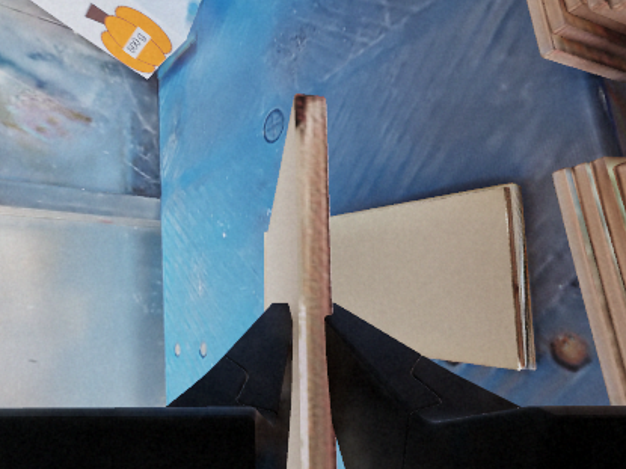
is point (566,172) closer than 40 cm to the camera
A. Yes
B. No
A
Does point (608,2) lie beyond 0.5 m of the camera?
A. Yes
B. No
B
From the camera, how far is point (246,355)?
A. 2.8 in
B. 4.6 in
A
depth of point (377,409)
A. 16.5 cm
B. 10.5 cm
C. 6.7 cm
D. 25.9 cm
C
